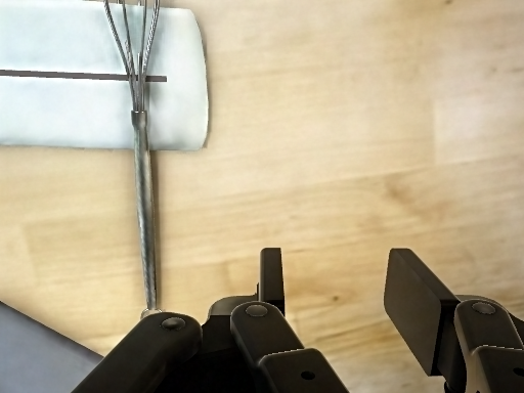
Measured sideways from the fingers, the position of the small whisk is 7.3 cm to the left.
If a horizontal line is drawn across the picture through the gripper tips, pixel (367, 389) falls below it.
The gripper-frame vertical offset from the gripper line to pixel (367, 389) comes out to 11.6 cm down.
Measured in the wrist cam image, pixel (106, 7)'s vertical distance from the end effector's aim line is 8.2 cm up.
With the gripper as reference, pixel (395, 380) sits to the right.
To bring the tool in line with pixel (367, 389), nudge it right.
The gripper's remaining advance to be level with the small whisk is 8.7 cm.
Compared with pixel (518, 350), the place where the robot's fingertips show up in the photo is higher.
